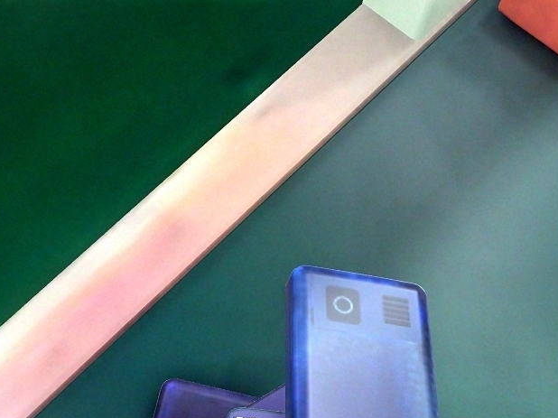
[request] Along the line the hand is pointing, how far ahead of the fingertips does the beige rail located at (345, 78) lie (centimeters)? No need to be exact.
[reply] About 26 centimeters
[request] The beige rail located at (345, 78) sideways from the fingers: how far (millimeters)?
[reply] 65 millimeters right
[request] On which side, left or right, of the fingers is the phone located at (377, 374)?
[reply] Right
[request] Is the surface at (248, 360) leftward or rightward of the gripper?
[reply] Right
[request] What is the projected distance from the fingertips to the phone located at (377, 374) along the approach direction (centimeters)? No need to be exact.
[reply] About 11 centimeters
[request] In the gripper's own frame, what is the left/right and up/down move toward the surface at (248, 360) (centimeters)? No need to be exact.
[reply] 2 centimeters right / 3 centimeters down
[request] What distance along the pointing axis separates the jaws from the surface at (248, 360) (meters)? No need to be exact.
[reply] About 0.18 meters
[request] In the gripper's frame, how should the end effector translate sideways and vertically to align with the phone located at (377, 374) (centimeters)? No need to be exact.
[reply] 6 centimeters right / 2 centimeters down
